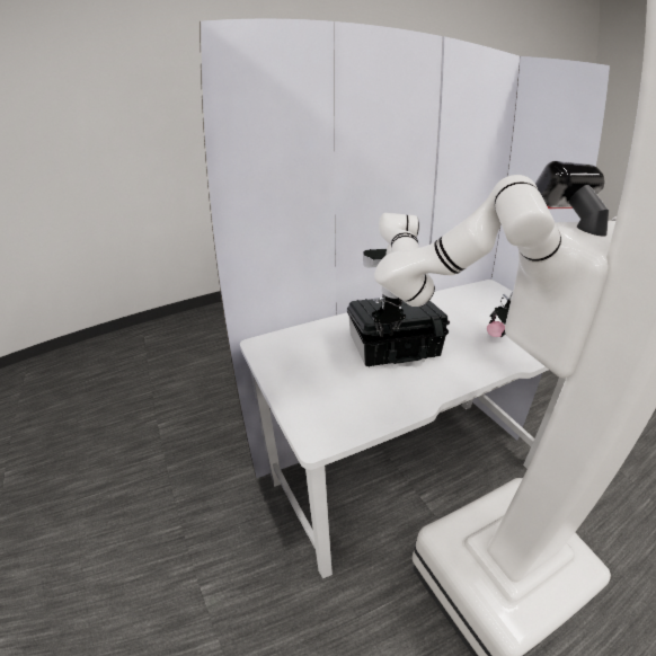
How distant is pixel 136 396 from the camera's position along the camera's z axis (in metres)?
2.289

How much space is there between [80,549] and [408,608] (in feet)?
4.591

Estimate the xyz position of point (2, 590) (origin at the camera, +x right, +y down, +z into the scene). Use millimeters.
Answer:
(-1471, 1088, 1156)

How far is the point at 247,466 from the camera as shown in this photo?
1.841 metres

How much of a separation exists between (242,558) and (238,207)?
1281 mm

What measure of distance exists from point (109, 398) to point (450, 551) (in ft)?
6.874

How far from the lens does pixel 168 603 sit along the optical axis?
1236 millimetres

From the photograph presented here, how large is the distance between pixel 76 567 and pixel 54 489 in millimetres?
505

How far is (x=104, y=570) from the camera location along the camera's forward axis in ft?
4.355

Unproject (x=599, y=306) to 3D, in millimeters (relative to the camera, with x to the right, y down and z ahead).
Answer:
(468, -48, 610)

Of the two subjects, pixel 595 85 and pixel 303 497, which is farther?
pixel 303 497

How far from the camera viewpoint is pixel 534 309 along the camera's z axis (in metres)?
0.732

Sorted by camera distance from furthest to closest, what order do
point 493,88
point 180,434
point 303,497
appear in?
point 180,434 → point 303,497 → point 493,88

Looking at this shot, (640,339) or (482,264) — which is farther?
(482,264)

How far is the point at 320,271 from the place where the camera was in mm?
1429

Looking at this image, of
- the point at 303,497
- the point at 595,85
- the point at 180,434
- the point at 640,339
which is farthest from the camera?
the point at 180,434

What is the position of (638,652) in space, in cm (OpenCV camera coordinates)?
(115.6, 119.0, 87.6)

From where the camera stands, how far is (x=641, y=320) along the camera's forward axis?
20.90 inches

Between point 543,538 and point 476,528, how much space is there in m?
0.385

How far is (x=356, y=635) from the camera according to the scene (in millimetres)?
1145

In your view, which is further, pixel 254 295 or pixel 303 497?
pixel 303 497

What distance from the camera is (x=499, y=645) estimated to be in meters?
0.843

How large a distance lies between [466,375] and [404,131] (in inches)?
33.11
